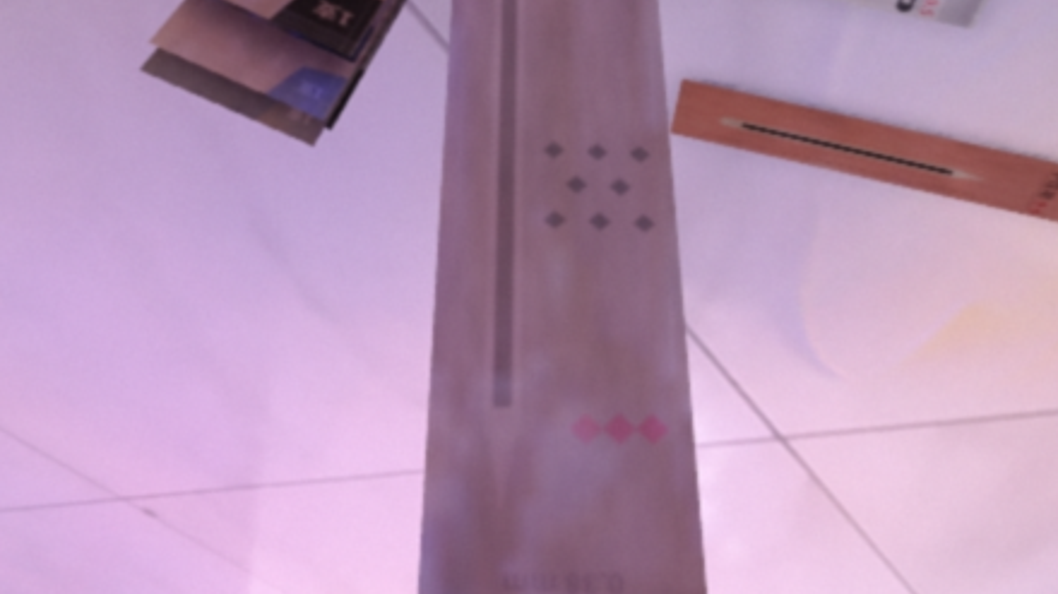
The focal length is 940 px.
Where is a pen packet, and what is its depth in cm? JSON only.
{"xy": [583, 559], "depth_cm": 10.5}
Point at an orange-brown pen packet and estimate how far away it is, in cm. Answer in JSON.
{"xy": [864, 159], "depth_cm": 40.7}
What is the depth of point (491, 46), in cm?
13.8
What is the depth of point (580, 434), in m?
0.111
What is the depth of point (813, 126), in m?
0.400
